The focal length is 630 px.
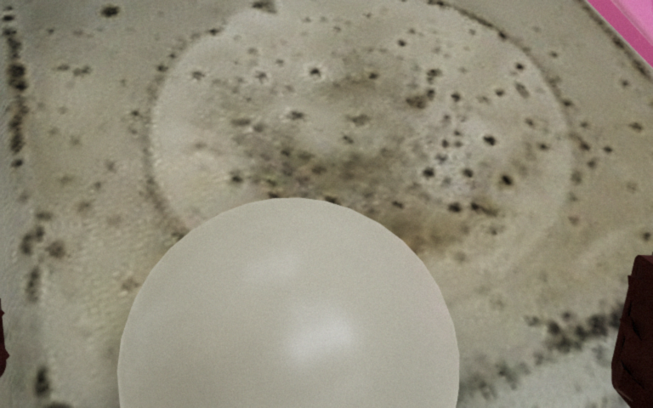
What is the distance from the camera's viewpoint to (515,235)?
0.422 feet

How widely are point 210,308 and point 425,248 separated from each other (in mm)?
65

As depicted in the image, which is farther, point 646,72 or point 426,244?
point 646,72

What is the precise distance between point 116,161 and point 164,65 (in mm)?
30

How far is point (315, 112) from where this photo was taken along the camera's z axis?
0.145m

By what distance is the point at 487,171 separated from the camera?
0.137 meters

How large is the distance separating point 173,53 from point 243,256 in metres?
0.095

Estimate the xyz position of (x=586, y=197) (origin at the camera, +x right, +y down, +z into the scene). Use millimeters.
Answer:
(56, -1, 135)

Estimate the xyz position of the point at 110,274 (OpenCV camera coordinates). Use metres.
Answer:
(-0.041, 0.013, 0.120)

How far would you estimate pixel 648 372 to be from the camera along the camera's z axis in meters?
0.066

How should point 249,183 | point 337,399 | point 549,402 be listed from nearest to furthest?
point 337,399 → point 549,402 → point 249,183

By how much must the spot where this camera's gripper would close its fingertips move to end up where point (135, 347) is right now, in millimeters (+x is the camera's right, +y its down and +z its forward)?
(-22, 5, 3)

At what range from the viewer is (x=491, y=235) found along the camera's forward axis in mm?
128

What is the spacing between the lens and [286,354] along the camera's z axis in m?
0.067

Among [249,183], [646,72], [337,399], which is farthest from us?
[646,72]

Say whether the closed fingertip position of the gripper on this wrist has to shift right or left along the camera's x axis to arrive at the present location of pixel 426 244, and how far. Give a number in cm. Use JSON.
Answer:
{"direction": "right", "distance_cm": 2.1}

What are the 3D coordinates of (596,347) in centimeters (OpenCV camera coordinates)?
(5.0, 2.6, 11.6)

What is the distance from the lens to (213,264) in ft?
0.241

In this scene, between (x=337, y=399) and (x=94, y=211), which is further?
(x=94, y=211)

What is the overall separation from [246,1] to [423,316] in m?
0.117

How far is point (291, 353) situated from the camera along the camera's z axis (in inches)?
2.63

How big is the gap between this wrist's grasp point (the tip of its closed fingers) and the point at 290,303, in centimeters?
0.4

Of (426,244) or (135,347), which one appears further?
(426,244)

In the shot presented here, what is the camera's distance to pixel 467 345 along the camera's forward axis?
115 mm

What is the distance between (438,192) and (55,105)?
3.48 inches

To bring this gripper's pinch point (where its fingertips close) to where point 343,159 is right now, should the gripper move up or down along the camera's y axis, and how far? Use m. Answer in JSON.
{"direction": "up", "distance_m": 0.022}
